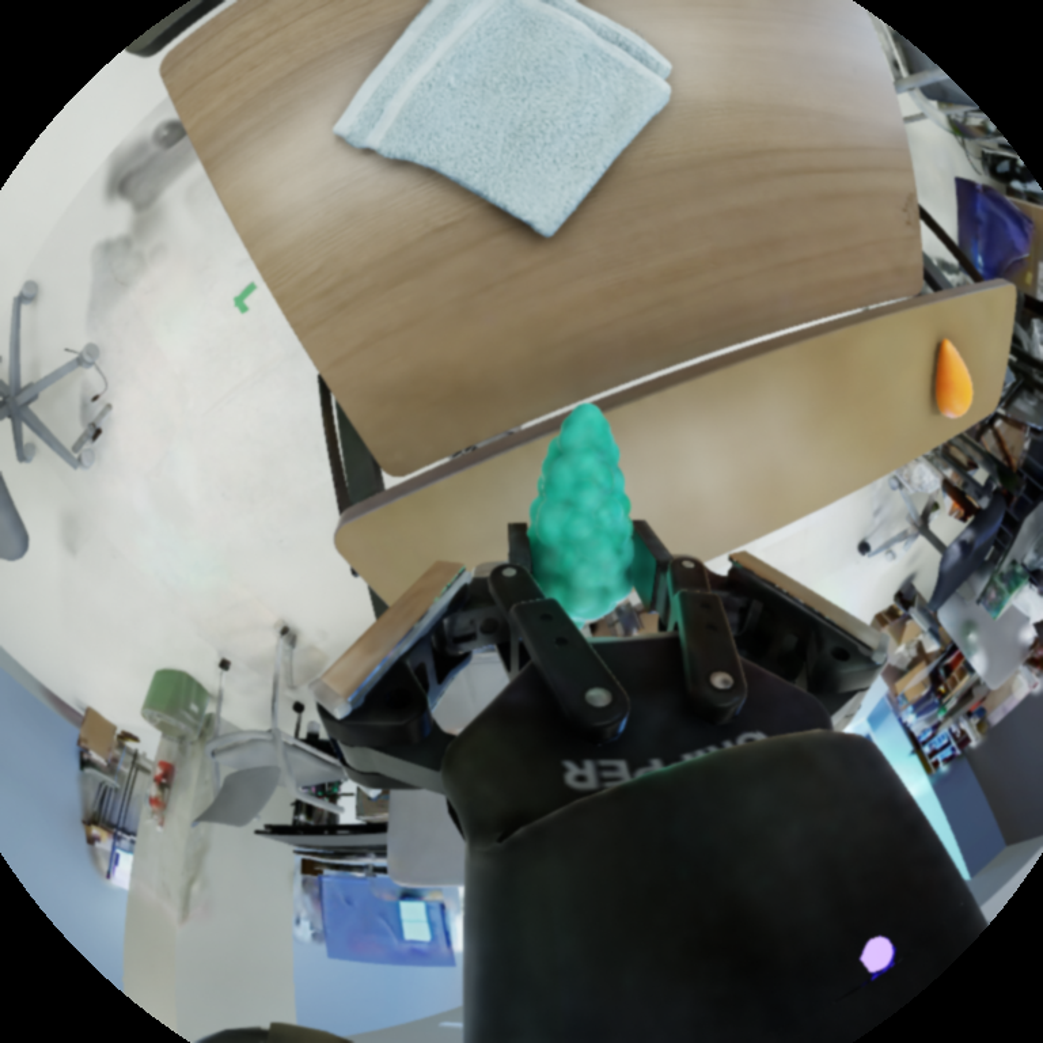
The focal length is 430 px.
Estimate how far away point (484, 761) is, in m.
0.066
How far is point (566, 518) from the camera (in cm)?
13.5
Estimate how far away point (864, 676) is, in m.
0.076
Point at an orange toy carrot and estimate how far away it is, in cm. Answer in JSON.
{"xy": [955, 393], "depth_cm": 19.4}
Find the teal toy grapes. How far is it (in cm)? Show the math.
Location: (572, 533)
Edges: (570, 413), (586, 620)
Size in pixels = sqrt((586 - 570)^2 + (620 - 413)^2) = 208 px
Physical size: about 7.2 cm
Distance from the camera = focal length * physical size / size in pixels = 430 * 7.2 / 208 = 14.9 cm
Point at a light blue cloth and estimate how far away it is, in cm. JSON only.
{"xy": [456, 82], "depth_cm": 16.3}
